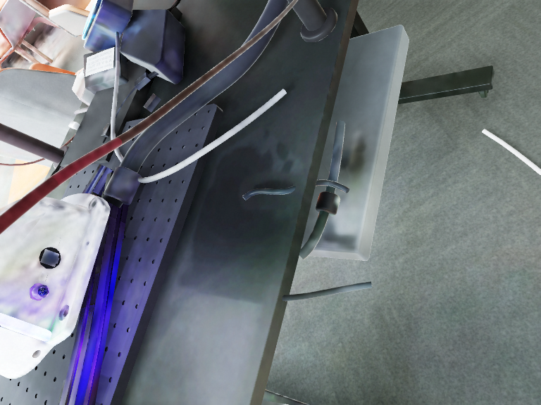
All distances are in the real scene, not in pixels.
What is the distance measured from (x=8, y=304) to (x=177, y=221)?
184mm

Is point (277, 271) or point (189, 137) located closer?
point (277, 271)

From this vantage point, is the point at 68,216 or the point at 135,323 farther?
the point at 68,216

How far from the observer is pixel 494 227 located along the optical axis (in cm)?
101.3

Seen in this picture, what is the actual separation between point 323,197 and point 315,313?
810 mm

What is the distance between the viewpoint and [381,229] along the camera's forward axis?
1.182m

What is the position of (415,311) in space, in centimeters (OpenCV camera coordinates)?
(36.1, 27.3, 103.2)

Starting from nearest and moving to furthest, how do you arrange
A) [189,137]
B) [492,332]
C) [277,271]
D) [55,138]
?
1. [277,271]
2. [189,137]
3. [492,332]
4. [55,138]

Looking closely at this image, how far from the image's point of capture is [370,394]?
1.008 metres

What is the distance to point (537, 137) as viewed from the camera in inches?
41.25

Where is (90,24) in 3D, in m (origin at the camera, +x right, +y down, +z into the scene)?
(-0.331, -0.327, 0.762)

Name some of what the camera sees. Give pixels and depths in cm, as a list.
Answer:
- black box (157, 36): 65.3 cm
- white cable (281, 94): 46.6 cm

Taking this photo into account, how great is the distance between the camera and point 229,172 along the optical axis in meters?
0.481

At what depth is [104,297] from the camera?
18.94 inches

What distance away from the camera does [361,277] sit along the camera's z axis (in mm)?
1154

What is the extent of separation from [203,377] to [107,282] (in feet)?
0.607

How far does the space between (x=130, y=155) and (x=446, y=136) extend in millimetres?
958

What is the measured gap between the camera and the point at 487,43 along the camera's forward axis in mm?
1253
